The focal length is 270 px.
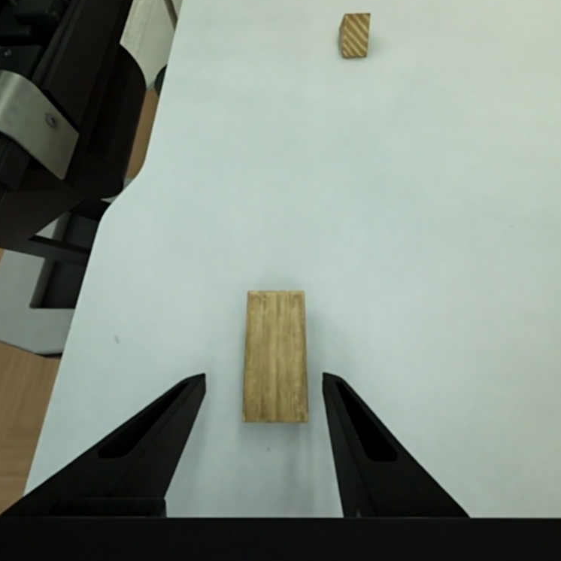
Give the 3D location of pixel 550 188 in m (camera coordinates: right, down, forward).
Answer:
(0.209, -0.071, 0.205)

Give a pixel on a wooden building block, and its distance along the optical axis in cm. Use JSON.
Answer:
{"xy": [359, 22], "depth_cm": 25.1}

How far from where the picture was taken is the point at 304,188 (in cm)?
21.2

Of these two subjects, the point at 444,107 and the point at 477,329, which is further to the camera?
the point at 444,107

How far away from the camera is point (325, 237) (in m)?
0.20

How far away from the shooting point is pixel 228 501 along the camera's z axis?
0.476 ft

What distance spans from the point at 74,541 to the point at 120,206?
0.22 meters

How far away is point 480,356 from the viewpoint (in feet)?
0.54

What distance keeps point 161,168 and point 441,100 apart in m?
0.26

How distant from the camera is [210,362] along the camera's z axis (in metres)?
0.17

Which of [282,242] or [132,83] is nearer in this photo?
[282,242]

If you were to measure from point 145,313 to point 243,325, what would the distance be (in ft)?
0.22

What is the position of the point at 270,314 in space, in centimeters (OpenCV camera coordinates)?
(-0.5, 1.7, 13.3)

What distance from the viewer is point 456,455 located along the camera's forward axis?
0.15 m

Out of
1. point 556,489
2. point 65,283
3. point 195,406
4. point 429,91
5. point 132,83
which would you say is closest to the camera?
point 195,406

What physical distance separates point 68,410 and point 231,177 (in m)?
0.19

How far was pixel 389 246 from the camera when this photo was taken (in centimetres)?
19.3

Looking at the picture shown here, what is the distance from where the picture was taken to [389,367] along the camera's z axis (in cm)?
16.5
